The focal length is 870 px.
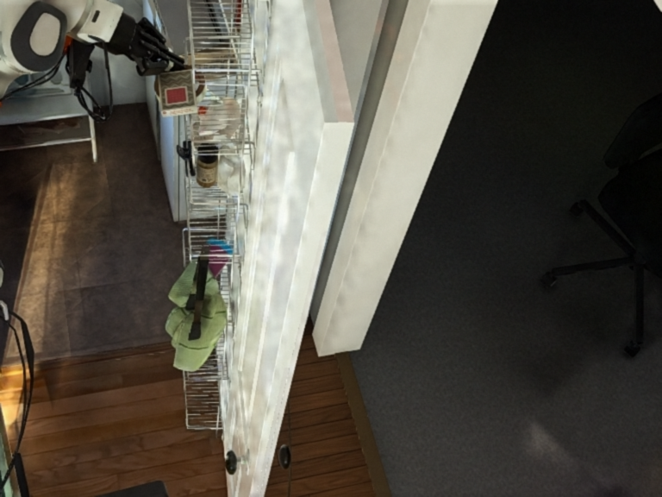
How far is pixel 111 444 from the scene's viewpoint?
2836mm

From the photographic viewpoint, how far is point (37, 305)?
3.066 meters

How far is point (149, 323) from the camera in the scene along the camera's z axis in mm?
3097

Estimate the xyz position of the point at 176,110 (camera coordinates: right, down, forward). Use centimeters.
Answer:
(-27.8, -24.9, 157.4)

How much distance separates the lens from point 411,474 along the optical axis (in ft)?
9.618

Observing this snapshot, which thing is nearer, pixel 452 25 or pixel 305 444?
pixel 452 25

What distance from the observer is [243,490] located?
2.219 metres

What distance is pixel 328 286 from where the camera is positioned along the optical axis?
112.86 inches

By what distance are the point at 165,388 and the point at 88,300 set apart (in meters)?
0.438

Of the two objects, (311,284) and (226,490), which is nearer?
(311,284)

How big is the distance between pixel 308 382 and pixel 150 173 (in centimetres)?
106.4

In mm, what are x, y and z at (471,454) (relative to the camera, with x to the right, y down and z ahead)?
(482, 707, 3007)

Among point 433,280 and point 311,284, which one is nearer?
point 311,284

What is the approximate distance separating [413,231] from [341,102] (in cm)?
251.2

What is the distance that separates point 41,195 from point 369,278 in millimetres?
1377

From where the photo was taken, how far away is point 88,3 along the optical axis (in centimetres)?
147.0

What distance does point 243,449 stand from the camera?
7.131ft
